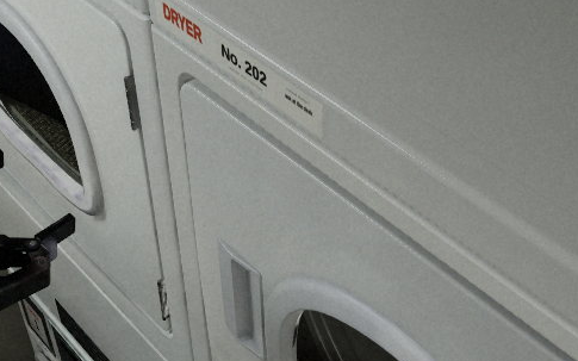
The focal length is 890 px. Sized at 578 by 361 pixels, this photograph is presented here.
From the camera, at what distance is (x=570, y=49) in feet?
2.259

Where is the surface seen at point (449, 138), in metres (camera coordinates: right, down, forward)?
(0.109, -0.028, 0.605)

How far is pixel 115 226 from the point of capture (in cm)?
114.0

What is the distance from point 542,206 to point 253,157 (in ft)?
0.923

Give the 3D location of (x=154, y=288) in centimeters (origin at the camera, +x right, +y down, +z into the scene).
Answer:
(-17.1, 13.7, 112.8)

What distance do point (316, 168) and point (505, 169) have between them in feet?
0.563

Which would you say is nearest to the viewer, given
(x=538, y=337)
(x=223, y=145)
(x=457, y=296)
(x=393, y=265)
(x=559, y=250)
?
(x=559, y=250)

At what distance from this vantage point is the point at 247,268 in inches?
33.79

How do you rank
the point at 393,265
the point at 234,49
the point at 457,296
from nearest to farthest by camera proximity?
the point at 457,296
the point at 393,265
the point at 234,49

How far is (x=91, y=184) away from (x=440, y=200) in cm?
62.1

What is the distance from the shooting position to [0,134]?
1368mm

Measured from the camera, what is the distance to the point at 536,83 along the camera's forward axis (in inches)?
25.72

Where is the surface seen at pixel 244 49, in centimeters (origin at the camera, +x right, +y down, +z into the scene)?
(-3.5, -10.3, 70.1)

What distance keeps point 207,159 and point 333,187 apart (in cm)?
18.2

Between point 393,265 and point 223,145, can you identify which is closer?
point 393,265

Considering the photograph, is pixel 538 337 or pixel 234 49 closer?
pixel 538 337

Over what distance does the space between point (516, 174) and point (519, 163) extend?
11mm

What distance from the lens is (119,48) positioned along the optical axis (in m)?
0.889

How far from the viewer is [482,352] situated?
0.619 metres

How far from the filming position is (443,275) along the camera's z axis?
0.615m

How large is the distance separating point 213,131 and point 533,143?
303mm

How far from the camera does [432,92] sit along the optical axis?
0.646 m
